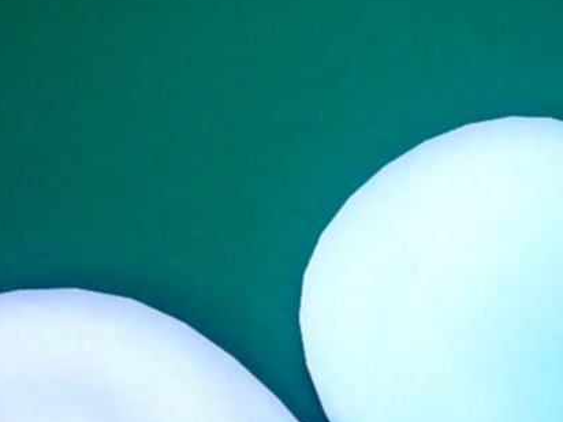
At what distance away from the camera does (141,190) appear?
0.965 m

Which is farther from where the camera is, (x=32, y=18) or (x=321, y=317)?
(x=32, y=18)

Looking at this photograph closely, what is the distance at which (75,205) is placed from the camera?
96.3cm

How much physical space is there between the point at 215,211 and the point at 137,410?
3.03 inches

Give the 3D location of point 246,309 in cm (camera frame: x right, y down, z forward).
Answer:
(-0.9, 2.7, 94.3)

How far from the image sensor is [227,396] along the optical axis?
913 millimetres

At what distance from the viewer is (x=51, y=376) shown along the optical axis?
3.007ft

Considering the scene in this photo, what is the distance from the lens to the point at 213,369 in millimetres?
919

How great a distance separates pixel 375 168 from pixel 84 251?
8.4 centimetres

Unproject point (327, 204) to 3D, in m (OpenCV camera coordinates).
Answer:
(0.013, -0.002, 0.959)

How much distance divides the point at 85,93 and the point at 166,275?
0.065 meters

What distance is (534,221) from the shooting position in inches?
36.90

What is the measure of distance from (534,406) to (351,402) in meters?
0.049

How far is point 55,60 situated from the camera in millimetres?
989

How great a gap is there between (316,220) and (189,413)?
7.8cm

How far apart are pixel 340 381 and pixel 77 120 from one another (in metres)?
0.117

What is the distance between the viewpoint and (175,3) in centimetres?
99.7

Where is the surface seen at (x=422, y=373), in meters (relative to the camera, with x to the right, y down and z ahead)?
(0.037, 0.043, 0.914)

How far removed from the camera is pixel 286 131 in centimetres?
97.2
